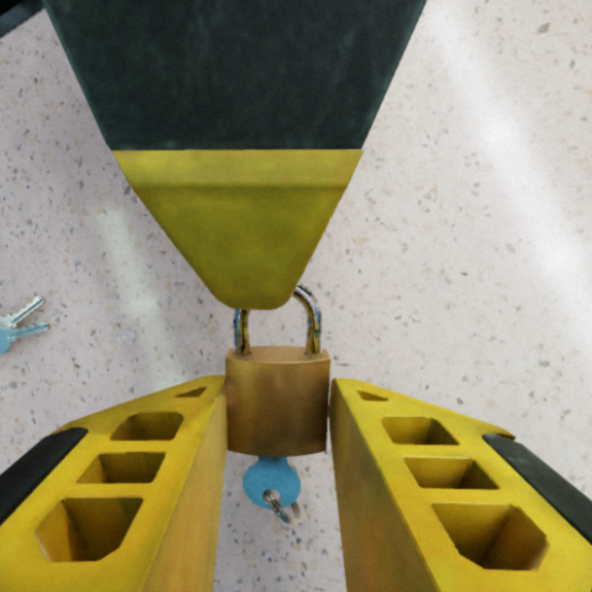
Which one's further back, the keys at pixel (5,334) or the brass padlock at pixel (294,403)? the keys
Which one's further back, the spot at (308,340) or the spot at (430,129)? the spot at (430,129)
Which one's further back, the spot at (551,180) or the spot at (257,280)? the spot at (551,180)
Which one's further back, the spot at (229,326) or the spot at (279,80)? the spot at (229,326)
How much distance separates the camera from the spot at (334,341), in centimeters? approximately 17.3 cm
